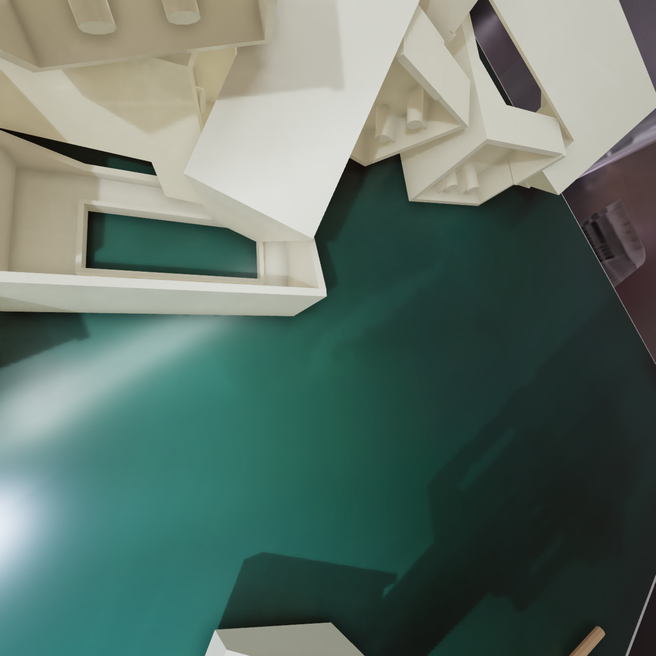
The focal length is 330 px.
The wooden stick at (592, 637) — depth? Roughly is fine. Depth: 17 centimeters.
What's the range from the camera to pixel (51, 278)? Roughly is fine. 7 centimeters.
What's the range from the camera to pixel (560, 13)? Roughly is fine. Roughly 12 centimeters.
